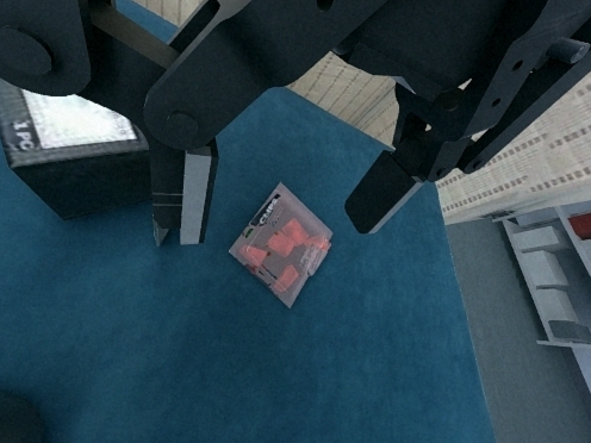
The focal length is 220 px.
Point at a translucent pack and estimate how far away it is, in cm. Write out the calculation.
Location: (290, 254)
Edge pixels: (252, 220), (316, 268)
Span in the image = √((316 - 252)² + (268 - 220)²) = 80 px
True span ≈ 11.1 cm
Distance from the camera = focal length · true span / span in the image = 220 · 11.1 / 80 = 30.5 cm
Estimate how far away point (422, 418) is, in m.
0.310
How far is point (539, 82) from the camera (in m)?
0.072
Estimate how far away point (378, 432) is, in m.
0.273
